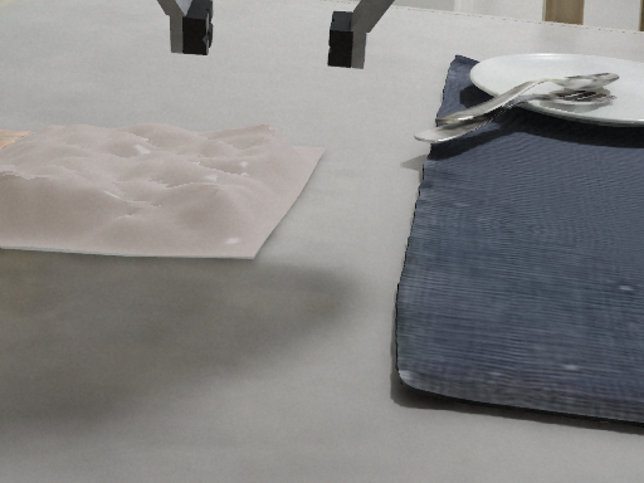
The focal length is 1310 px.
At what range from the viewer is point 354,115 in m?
0.677

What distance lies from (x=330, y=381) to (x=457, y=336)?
52mm

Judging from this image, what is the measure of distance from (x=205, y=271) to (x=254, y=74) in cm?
29.1

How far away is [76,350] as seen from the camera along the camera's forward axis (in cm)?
40.3

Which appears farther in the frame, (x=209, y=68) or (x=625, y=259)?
(x=209, y=68)

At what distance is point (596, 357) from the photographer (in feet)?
1.374

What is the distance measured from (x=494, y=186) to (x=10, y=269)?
22.1cm

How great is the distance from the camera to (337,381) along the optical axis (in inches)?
15.60

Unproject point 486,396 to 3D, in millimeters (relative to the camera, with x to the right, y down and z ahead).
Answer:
(48, 46, 387)

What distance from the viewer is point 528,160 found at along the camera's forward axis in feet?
2.022

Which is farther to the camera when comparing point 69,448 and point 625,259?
point 625,259

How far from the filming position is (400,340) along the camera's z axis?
41.9cm

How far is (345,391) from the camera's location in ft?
1.282

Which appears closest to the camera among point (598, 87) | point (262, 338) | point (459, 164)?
point (262, 338)

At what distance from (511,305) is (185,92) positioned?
294 mm

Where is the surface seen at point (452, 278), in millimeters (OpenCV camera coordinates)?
(47, 13, 472)

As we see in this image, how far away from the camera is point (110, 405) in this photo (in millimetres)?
372
